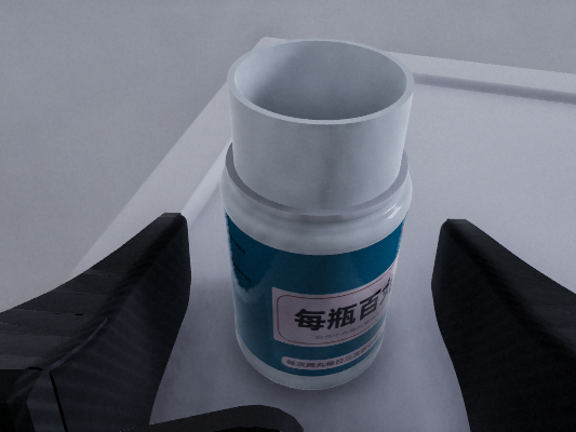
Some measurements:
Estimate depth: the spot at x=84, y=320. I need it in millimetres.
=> Depth: 73 millimetres.
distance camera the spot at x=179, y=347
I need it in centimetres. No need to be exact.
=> Somewhere near 13 centimetres.
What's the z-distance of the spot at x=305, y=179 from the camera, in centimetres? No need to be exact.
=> 8 centimetres or so.
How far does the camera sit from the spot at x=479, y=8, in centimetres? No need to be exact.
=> Maybe 30 centimetres.
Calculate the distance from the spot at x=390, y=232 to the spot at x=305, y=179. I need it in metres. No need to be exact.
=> Best guess: 0.02 metres.
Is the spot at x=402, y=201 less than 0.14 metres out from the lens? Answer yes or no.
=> yes
